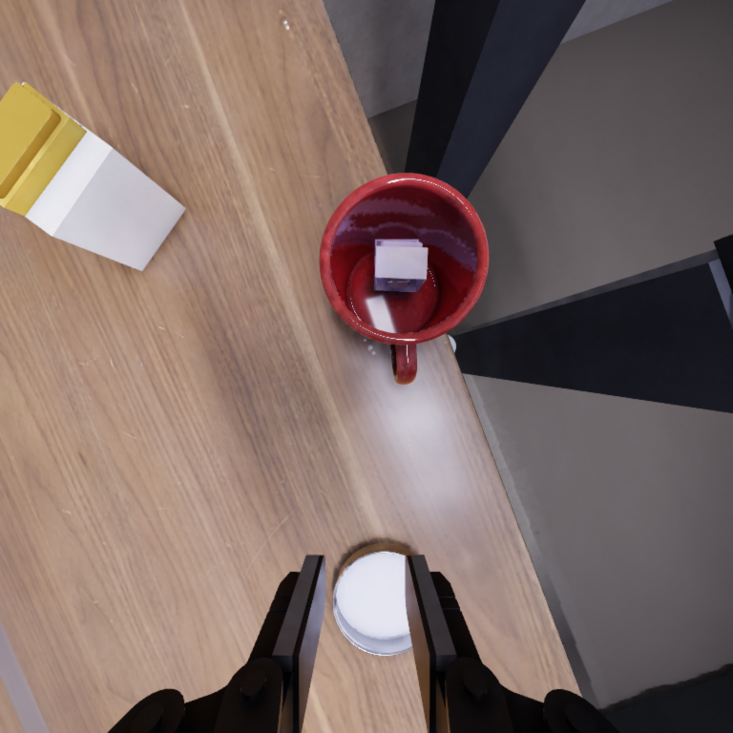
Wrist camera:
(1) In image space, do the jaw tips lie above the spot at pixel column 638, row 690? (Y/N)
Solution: Y
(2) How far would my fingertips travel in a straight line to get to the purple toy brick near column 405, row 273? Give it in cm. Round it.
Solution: 16cm
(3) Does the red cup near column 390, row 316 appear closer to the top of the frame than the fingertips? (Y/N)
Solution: Y
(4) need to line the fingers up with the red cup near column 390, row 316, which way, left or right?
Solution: right
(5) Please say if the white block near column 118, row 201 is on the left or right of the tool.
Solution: left
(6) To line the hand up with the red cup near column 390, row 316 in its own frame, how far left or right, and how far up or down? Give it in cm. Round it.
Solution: right: 2cm, then up: 12cm
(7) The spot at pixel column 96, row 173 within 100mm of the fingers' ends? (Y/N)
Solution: N
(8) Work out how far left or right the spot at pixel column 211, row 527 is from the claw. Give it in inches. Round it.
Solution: left: 5in
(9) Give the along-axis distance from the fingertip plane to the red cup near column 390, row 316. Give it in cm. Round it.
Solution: 13cm
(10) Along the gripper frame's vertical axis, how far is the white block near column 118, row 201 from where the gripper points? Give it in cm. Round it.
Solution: up: 19cm
